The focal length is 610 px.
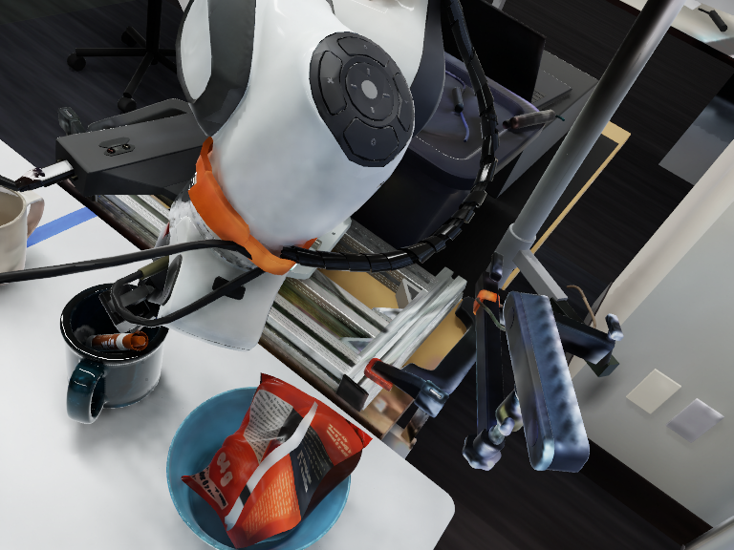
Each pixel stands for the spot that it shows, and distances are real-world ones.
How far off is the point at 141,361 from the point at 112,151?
0.27m

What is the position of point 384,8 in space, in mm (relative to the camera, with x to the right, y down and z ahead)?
(12, -180, 414)

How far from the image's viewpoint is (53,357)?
2.222ft

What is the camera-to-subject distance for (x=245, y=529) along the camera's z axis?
0.56 m

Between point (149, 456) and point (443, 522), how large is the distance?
325 mm

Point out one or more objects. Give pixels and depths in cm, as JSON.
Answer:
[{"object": "red snack bag", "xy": [298, 471], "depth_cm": 58.0}, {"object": "chair", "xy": [125, 100], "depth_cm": 223.7}]

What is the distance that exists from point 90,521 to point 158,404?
0.453 feet

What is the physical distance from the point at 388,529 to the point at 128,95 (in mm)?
2039

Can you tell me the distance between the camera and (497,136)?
1.543 ft

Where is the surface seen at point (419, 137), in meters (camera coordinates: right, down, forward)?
(0.071, -0.187, 0.835)

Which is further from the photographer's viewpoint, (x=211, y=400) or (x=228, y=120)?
(x=211, y=400)

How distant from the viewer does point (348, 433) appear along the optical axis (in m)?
0.62

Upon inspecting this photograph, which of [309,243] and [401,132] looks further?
[309,243]

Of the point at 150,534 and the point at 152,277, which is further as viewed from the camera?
the point at 150,534

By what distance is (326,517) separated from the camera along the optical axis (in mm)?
589

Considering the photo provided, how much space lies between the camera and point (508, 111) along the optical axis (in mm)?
974

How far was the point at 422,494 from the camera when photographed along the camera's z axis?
0.70 m

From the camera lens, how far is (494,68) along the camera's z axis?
1.10 m
